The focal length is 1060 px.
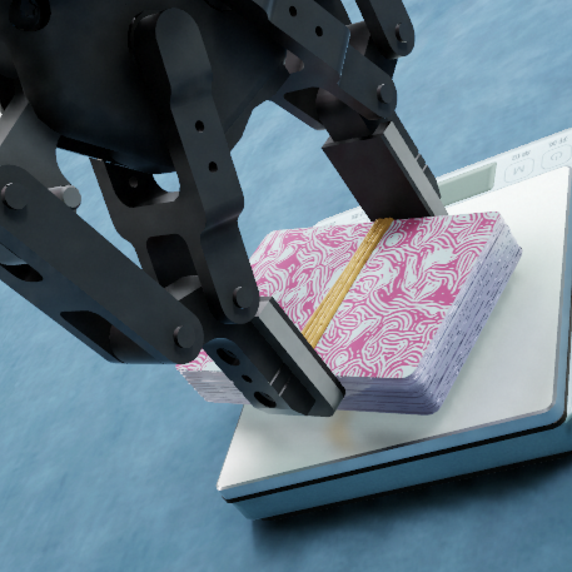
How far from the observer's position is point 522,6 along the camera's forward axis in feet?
1.489

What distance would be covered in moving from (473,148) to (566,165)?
0.264 feet

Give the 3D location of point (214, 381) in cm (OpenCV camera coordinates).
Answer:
(-2.0, 2.7, 30.2)

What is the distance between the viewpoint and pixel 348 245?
307 millimetres

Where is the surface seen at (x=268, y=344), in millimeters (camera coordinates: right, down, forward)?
(-4, 14, 255)

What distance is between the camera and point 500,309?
27.8cm

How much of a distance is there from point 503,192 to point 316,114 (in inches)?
2.61

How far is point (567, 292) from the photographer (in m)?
0.271

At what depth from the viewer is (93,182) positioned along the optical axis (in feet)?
1.957

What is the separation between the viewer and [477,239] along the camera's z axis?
0.899 feet

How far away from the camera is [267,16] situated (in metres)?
0.245

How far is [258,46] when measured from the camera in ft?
0.827

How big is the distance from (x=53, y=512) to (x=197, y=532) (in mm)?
76

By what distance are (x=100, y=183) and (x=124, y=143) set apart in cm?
2.7

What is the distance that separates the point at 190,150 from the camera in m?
0.229

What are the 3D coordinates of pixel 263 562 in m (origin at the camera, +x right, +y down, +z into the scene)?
(-0.006, 0.076, 0.286)
